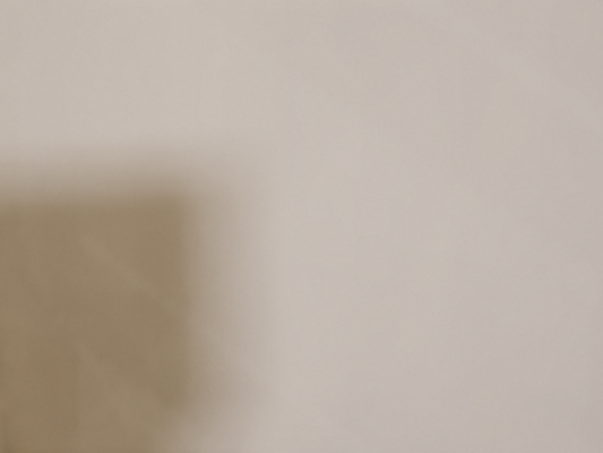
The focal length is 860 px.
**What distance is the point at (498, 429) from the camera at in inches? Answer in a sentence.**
The scene depth at the point at (498, 429) is 3.4 inches.

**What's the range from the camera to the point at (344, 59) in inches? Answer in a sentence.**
From where the picture was taken, the point at (344, 59) is about 2.9 inches away.

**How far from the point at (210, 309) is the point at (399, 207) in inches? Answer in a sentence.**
The estimated distance from the point at (210, 309) to the point at (399, 207) is 1.0 inches.

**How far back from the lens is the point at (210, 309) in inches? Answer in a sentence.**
Relative to the camera, the point at (210, 309) sits at a depth of 3.6 inches.

